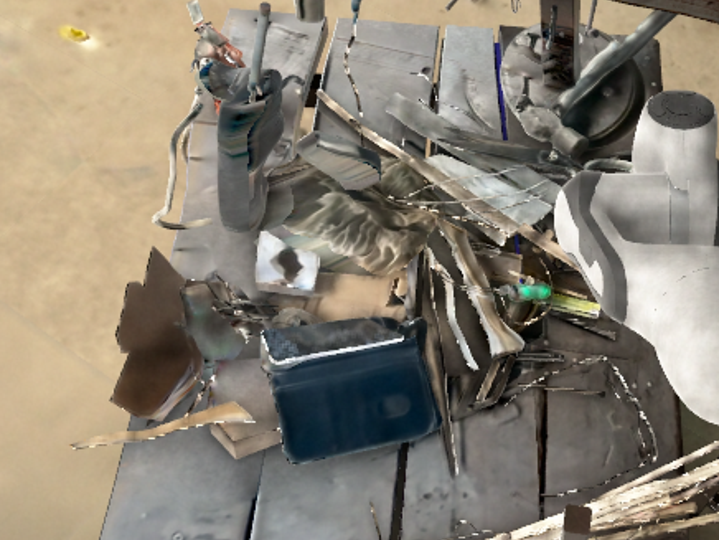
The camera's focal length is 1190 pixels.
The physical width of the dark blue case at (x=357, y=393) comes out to 0.18 metres.
